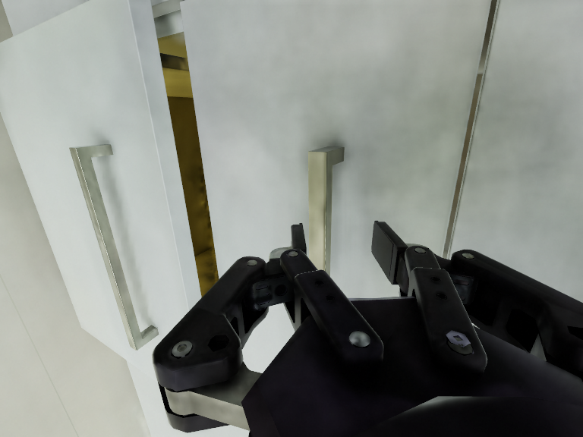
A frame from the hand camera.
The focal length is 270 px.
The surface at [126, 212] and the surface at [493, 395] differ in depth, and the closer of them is the surface at [493, 395].
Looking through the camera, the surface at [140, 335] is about 31.7 centimetres away.
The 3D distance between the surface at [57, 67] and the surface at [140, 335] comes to 29.7 centimetres.
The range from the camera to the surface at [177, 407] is 7.3 centimetres.
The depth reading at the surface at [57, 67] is 26.5 centimetres.
